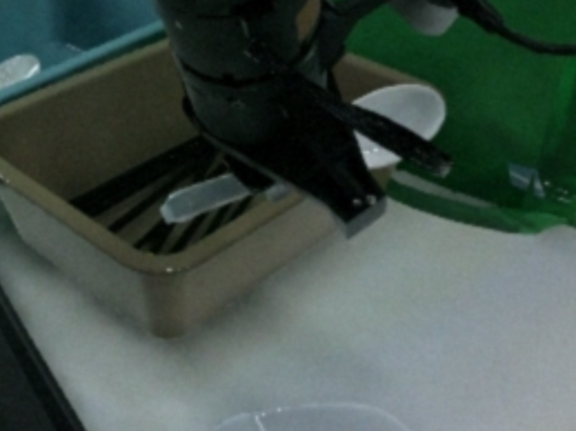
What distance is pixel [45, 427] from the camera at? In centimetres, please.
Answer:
48.1
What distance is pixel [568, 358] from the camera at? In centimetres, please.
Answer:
56.7
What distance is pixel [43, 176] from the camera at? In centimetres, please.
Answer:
63.1
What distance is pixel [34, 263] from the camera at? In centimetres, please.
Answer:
60.2
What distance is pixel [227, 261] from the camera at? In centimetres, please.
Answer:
53.2
